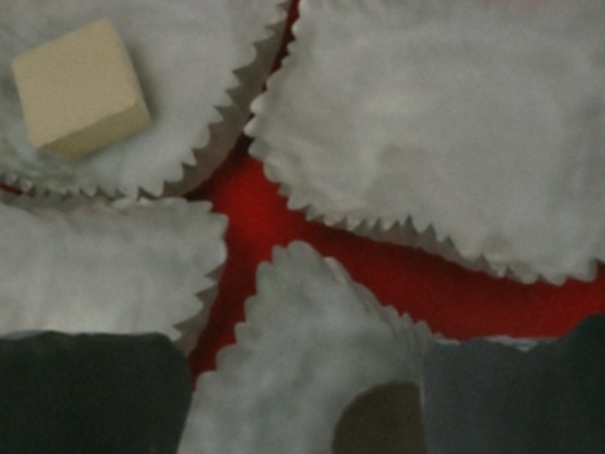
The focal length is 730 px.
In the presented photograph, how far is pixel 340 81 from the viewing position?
0.18m

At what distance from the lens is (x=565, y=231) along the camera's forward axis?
0.16 m

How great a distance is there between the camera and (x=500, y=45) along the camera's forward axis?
17.4 centimetres

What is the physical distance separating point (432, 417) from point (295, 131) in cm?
9.0

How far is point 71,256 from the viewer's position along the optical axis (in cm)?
18.5

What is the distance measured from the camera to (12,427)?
6.4cm

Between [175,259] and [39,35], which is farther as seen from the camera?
[39,35]

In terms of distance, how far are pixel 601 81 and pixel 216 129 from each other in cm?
8.9

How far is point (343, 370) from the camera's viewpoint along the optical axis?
16.3 centimetres

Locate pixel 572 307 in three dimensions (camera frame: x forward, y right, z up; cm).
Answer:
(15.6, 5.9, -1.8)

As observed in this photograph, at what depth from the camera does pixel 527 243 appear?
160 millimetres

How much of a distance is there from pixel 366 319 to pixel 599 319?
0.406 feet

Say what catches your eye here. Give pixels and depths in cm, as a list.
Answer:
- paper cup (481, 83): 17.4 cm
- white square chocolate (71, 84): 18.3 cm

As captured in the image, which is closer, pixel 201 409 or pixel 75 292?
pixel 201 409

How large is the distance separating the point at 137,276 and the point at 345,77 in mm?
70

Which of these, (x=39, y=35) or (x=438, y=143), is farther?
(x=39, y=35)

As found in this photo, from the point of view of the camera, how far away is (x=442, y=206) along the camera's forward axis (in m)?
0.17

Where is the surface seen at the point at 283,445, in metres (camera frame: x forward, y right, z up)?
(0.161, -0.004, -0.047)
